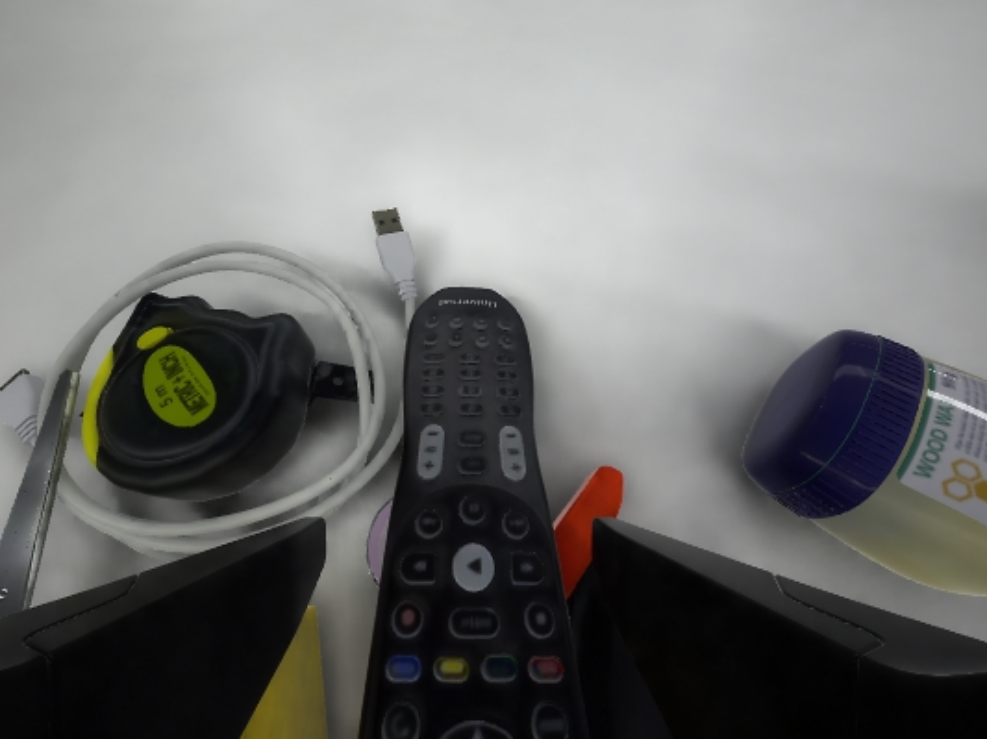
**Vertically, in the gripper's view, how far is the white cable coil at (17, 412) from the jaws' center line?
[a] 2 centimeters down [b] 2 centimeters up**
[b] 2 centimeters up

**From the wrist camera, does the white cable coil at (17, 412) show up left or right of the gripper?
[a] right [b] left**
[b] left

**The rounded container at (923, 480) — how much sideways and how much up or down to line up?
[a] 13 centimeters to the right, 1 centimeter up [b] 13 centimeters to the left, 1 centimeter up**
[a] 13 centimeters to the right, 1 centimeter up

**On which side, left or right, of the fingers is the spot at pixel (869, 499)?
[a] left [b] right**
[b] right

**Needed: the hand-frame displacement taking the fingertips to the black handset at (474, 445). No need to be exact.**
0 centimeters to the right, 1 centimeter up, 3 centimeters forward.

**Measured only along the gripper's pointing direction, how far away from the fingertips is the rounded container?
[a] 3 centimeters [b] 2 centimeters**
[b] 2 centimeters

